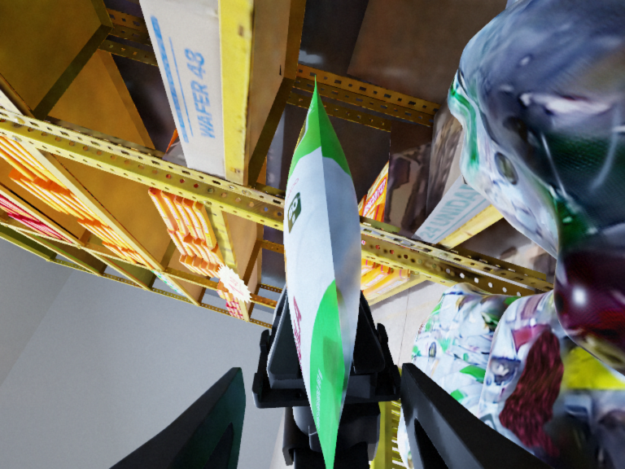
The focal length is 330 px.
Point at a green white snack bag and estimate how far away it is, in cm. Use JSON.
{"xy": [319, 294], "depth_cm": 10.0}
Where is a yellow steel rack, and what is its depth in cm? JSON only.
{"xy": [171, 167], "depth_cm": 53.9}
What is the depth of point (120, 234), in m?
1.023
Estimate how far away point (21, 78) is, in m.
0.511
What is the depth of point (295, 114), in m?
0.829
